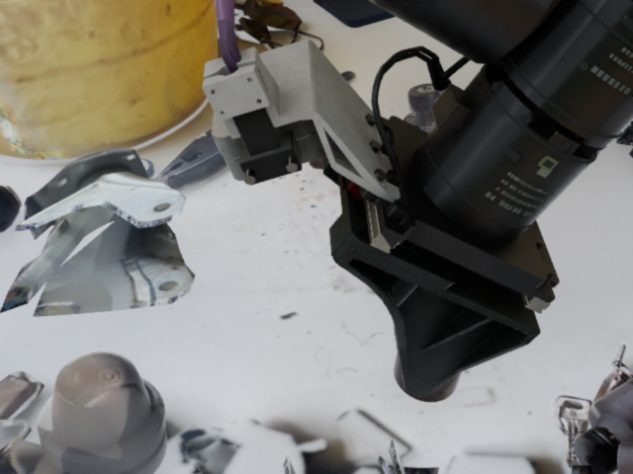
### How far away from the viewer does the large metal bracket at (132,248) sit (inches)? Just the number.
19.2

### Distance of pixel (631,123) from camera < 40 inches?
yes

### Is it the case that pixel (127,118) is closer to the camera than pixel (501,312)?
no

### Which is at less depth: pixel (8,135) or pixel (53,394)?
pixel (53,394)

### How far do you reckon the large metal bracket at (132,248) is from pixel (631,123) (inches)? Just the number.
13.7

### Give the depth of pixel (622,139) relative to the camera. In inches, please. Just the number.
23.4

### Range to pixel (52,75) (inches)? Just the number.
22.6

